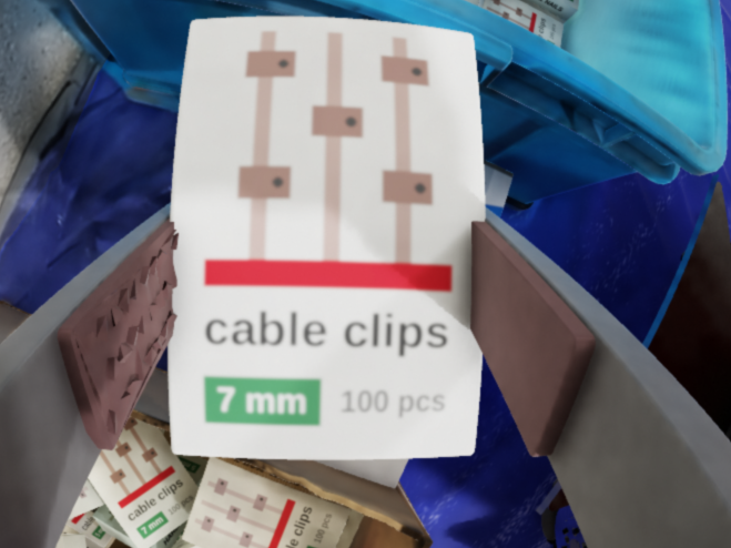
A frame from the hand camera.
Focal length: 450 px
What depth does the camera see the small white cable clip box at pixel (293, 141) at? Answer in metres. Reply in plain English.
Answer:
The camera is 0.083 meters from the small white cable clip box at pixel (293, 141).
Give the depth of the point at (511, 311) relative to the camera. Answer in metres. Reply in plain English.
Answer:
That's 0.066 meters.
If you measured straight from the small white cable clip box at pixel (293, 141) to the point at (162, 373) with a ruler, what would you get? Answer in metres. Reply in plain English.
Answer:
I'd say 0.330 meters.
